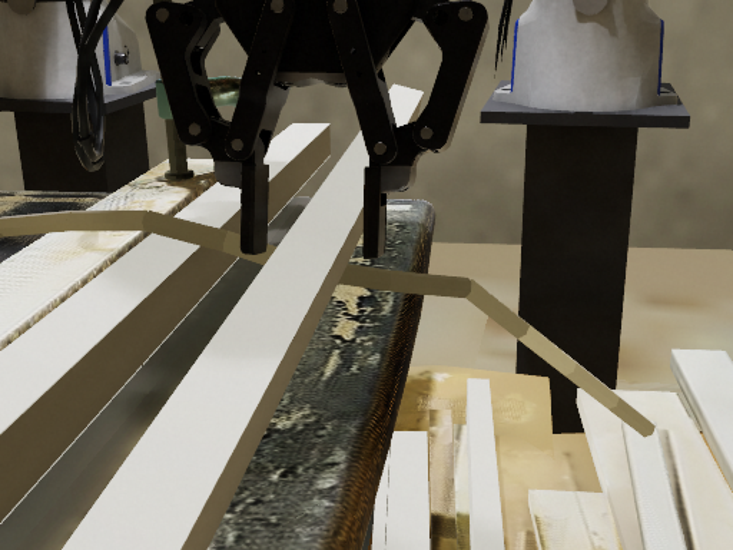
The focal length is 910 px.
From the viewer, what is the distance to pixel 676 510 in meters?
0.630

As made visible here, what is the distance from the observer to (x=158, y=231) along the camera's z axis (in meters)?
0.422

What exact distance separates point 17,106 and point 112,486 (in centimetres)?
90.8

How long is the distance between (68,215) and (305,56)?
14.6 cm

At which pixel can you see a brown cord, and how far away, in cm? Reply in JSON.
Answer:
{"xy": [620, 407], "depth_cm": 48.9}

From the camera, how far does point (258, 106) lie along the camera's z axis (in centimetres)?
36.8

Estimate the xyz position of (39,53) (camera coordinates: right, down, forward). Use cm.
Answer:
(-36.5, -24.7, 102.0)

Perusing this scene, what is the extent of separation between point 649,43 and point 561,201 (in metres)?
0.183

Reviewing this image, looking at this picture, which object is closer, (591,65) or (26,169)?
(591,65)

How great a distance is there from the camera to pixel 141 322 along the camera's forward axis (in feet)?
1.177

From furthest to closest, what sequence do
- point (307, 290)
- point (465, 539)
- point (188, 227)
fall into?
point (465, 539), point (188, 227), point (307, 290)

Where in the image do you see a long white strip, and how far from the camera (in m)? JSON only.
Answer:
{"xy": [229, 398], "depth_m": 0.260}

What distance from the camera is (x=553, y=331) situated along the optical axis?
103.5cm

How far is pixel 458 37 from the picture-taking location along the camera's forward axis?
13.92 inches

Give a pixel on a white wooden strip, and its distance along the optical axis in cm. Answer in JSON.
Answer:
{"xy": [491, 529], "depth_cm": 56.9}

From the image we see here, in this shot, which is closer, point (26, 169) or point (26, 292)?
point (26, 292)

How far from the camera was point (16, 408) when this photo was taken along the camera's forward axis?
27.3 cm

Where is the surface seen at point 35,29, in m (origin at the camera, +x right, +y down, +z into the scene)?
(-0.367, -0.272, 1.014)

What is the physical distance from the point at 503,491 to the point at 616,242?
388mm

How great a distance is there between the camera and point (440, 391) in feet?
2.816
